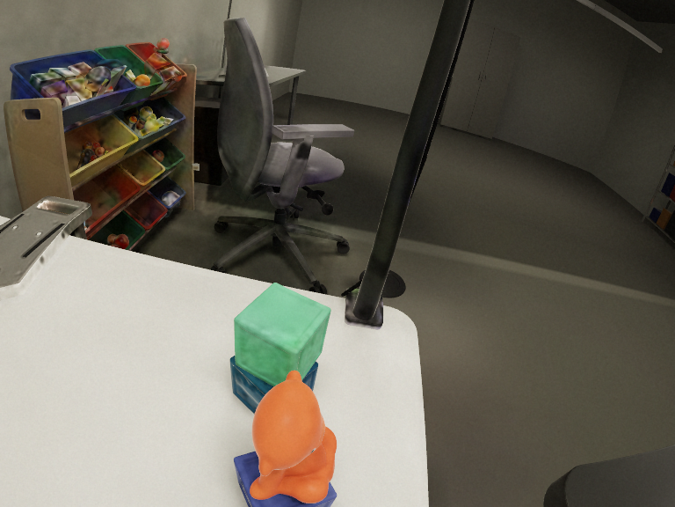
**Question:** The spot at pixel column 224, row 408 is further than the green block at column 286, row 335 by how much (inches)? Roughly is fine.
**Answer:** 2

**Question:** Tell me by how much the chair at column 249, row 112 is farther from the camera than the orange toy at column 307, row 468. (in inches) Roughly is fine.
**Answer:** 35

**Question:** camera to the spot at pixel column 224, row 463 longer than camera to the spot at pixel column 112, row 324? Answer yes or no.
**Answer:** no

**Question:** Distance of the spot at pixel column 475, row 328 from the lens (inches)? Roughly is fine.
**Answer:** 53

**Question:** From the camera, how far is the spot at pixel column 107, row 33 (inches)? Roughly is fine.
**Answer:** 45

